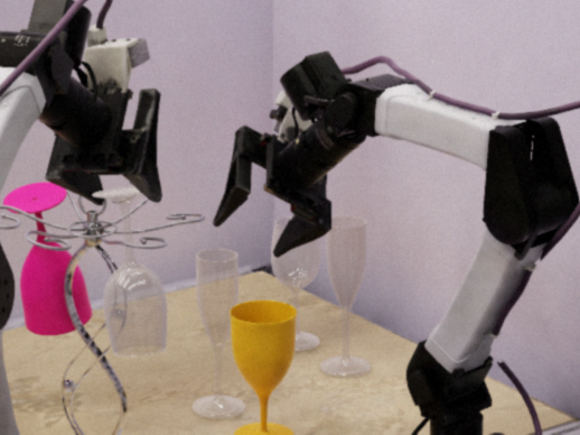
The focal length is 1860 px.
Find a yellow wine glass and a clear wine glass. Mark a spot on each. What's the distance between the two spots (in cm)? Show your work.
Yellow wine glass: pixel (262, 327), depth ~ 226.5 cm
Clear wine glass: pixel (145, 303), depth ~ 201.5 cm
Difference in the image plane ~ 15.0 cm
Depth difference = 226.5 - 201.5 = 25.0 cm
Distance = sqrt(difference in the image plane**2 + depth difference**2) = sqrt(15.0**2 + 25.0**2) = 29.2 cm
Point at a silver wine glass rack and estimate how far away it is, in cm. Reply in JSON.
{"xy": [89, 227], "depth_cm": 212.4}
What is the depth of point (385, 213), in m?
2.746
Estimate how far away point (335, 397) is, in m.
2.463
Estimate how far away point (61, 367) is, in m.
2.581
